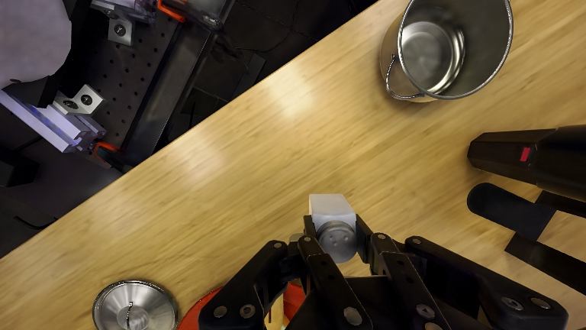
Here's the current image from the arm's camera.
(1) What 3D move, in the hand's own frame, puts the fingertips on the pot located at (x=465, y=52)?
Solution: Right 18.8 centimeters, up 17.7 centimeters and forward 10.9 centimeters.
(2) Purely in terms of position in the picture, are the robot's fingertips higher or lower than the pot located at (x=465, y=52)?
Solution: Lower.
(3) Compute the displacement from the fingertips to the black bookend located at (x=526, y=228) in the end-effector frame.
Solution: Right 33.1 centimeters, down 7.0 centimeters and forward 12.2 centimeters.
